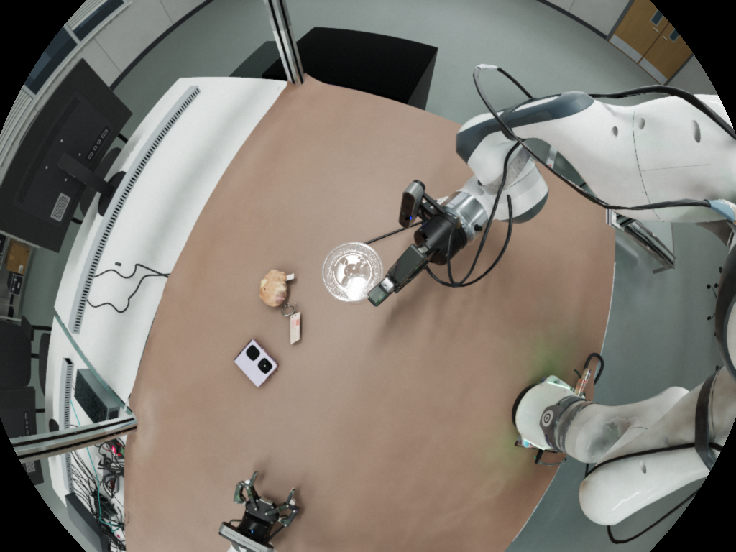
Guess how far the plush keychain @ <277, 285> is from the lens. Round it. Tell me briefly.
56 cm, roughly.
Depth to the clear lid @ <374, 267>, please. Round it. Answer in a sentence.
I'd say 43 cm.
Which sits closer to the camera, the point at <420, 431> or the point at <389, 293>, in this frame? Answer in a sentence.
I'd say the point at <389, 293>.
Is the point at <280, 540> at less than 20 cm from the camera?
no
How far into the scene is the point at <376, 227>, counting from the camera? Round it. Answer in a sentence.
Its depth is about 63 cm.
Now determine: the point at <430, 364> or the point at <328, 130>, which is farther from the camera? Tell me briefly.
Farther: the point at <328, 130>
